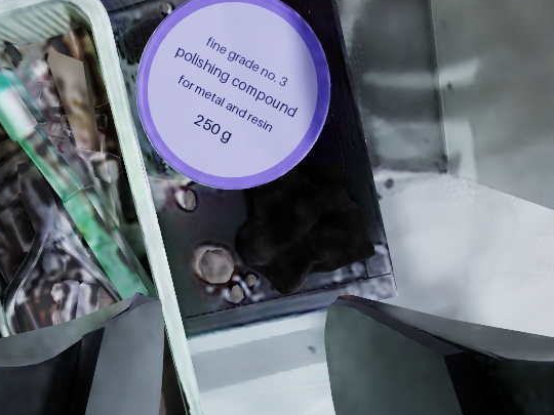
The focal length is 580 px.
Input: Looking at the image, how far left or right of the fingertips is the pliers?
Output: About 114 millimetres to the left, I think.
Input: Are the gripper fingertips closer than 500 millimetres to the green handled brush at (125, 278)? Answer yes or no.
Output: Yes.
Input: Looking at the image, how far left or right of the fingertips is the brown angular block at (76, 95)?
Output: It comes to 84 millimetres to the left.
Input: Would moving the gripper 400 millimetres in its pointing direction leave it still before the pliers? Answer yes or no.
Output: No.
